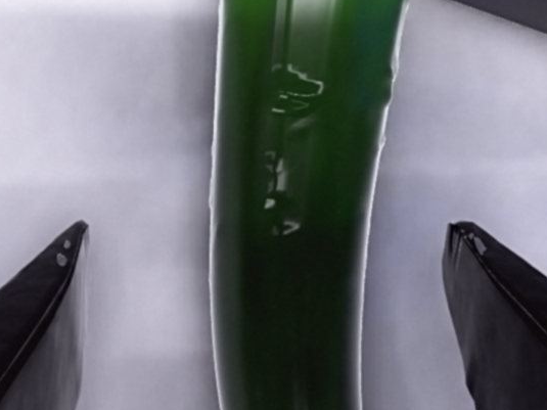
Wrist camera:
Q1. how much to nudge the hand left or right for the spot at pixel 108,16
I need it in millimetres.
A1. Left 29 mm

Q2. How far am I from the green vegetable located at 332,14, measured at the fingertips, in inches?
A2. 1.5 in

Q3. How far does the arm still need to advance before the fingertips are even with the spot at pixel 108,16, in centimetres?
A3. 4.9 cm

